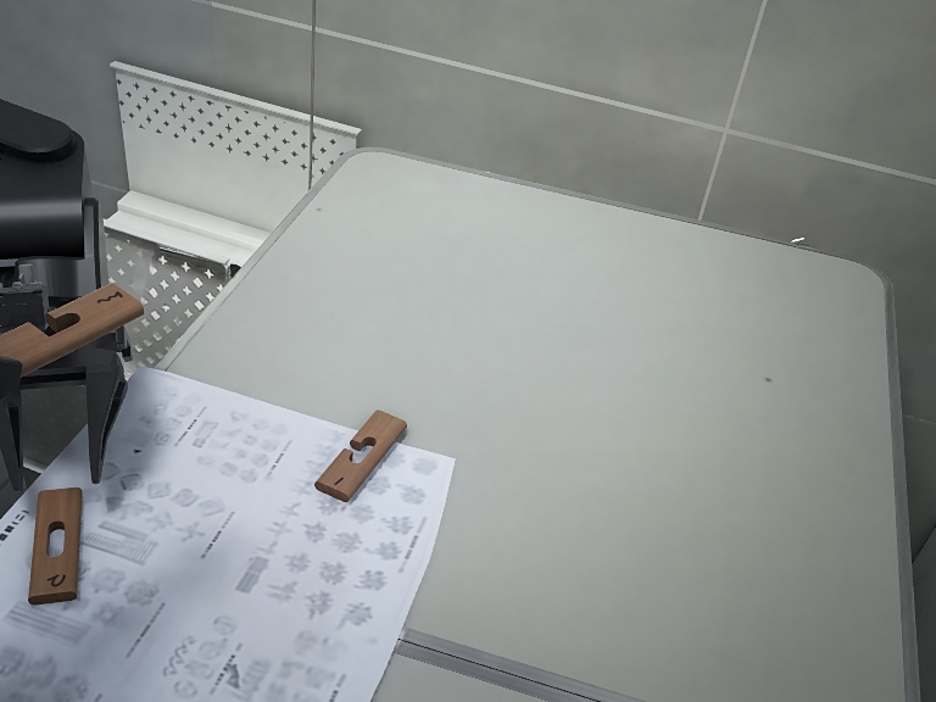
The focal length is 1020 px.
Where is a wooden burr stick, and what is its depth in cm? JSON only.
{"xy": [55, 570], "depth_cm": 65.2}
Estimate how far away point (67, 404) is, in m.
1.205
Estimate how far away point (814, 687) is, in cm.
66.0
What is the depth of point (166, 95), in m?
1.268
